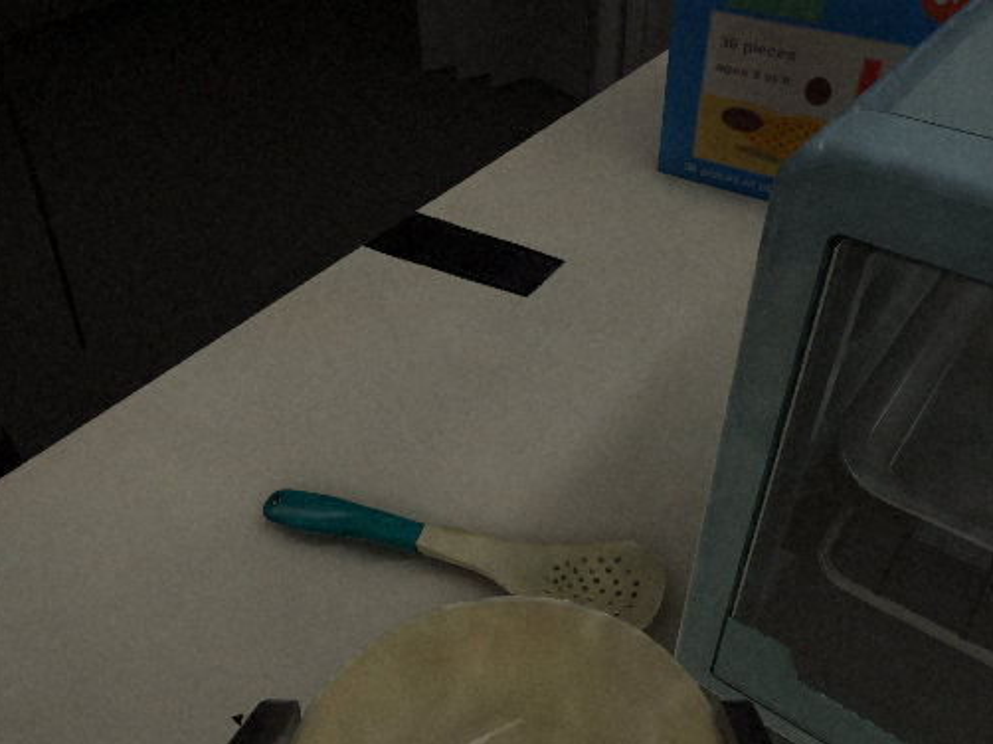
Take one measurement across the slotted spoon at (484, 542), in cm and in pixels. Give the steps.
Physical size ≈ 15.6 cm
Opposite edges: (289, 488), (662, 593)
Apparent size = √((662 - 289)² + (593 - 488)²) = 387 px
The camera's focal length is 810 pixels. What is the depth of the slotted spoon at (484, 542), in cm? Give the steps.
Depth = focal length · physical size / apparent size = 810 · 15.6 / 387 = 32.7 cm
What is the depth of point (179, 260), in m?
1.892
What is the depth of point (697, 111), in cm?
51.2
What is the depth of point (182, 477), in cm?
34.6
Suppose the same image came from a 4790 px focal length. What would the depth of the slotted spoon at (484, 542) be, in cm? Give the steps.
Depth = focal length · physical size / apparent size = 4790 · 15.6 / 387 = 193.1 cm
